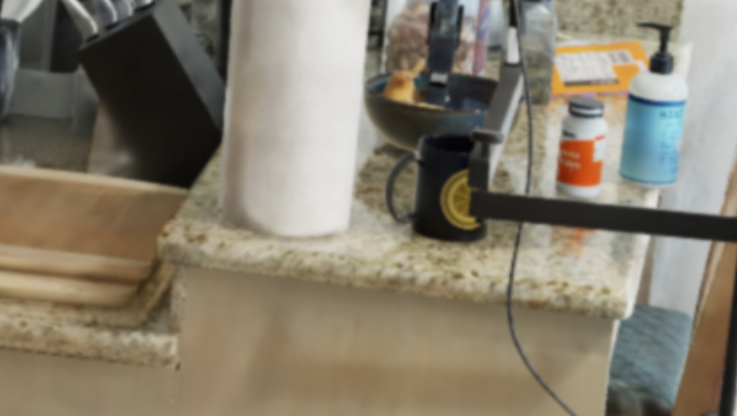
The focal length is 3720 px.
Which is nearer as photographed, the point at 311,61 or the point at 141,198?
the point at 311,61

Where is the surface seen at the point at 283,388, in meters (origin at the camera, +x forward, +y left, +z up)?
(3.948, 0.090, -0.191)

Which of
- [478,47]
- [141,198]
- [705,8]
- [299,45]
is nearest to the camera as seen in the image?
[299,45]

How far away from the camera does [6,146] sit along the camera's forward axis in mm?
4603

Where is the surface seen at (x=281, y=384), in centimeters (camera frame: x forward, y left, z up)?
(394.7, 9.2, -18.7)

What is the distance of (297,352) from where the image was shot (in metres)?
3.94

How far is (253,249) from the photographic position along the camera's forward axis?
3884mm

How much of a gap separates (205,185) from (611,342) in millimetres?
504

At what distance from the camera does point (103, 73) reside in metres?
4.45

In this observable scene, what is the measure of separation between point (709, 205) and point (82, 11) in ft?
3.36

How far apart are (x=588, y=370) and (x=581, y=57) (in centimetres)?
85.3

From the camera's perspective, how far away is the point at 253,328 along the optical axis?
3.93 m

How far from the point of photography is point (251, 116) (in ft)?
12.81

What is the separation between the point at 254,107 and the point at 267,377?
0.949 feet

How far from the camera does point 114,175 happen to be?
4477 mm

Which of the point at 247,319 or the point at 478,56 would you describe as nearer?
the point at 247,319

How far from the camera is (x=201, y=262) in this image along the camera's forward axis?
153.21 inches
